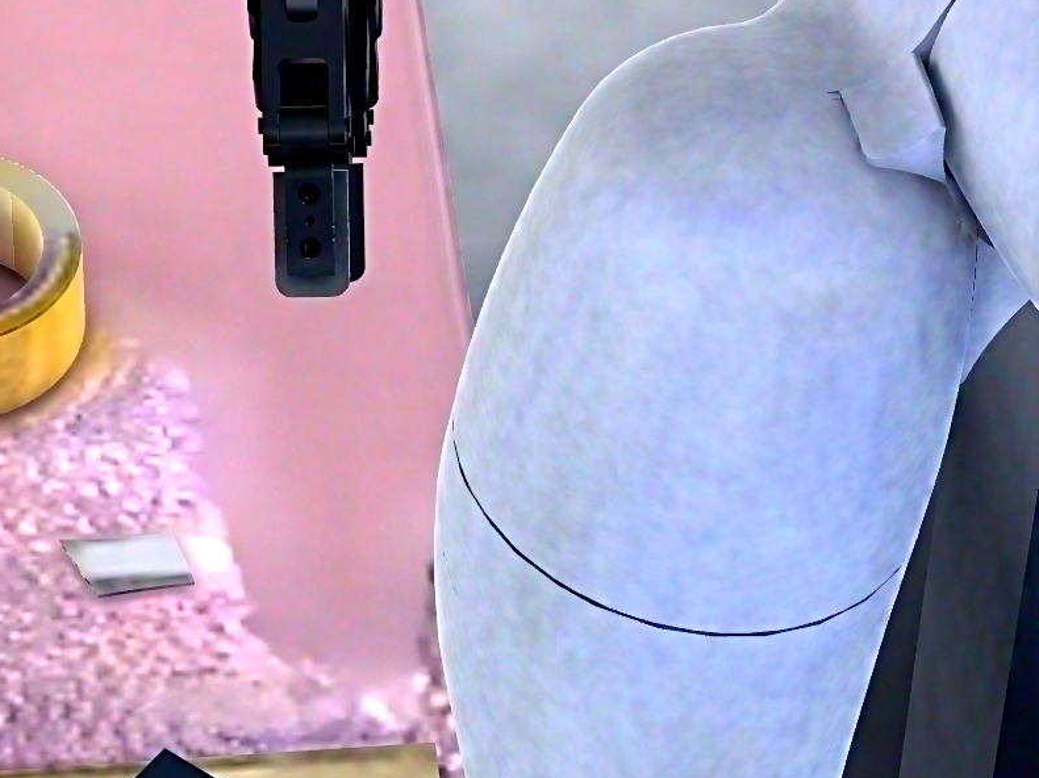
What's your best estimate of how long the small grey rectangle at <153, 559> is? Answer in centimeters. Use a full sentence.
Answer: From one end to the other, the small grey rectangle at <153, 559> is roughly 4cm.
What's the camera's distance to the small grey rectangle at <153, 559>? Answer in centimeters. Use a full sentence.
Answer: The picture puts the small grey rectangle at <153, 559> at a depth of 192cm.
